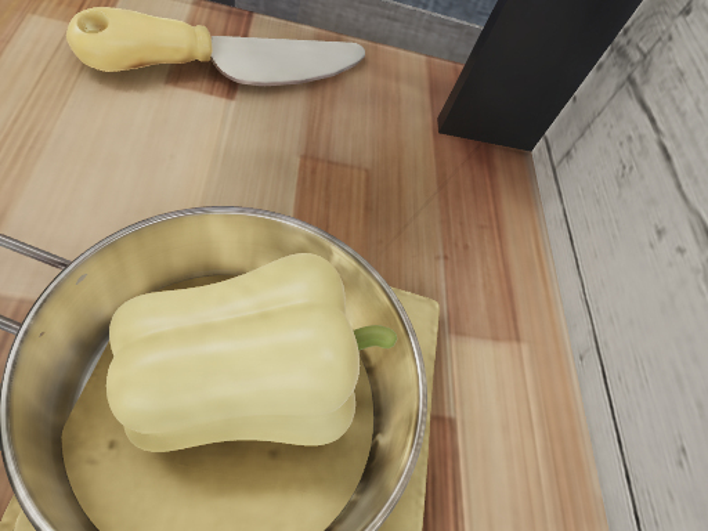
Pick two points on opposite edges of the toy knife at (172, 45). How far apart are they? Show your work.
Real span ~ 12.2 cm
Edge pixels: (66, 34), (352, 66)
Span in the image = sqrt((352 - 66)**2 + (66 - 34)**2) = 288 px
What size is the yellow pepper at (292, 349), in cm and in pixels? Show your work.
Real span ~ 6.9 cm
Edge pixels: (113, 357), (393, 345)
Span in the image = sqrt((393 - 113)**2 + (357 - 345)**2) = 280 px
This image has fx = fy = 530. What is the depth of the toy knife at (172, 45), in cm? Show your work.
Distance from the camera = focal length * real span / span in the image = 530 * 12.2 / 288 = 22.5 cm
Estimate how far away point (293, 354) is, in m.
0.118
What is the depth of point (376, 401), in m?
0.164
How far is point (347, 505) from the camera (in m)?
0.146
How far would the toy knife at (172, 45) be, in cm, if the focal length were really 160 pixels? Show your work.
Distance from the camera = focal length * real span / span in the image = 160 * 12.2 / 288 = 6.8 cm
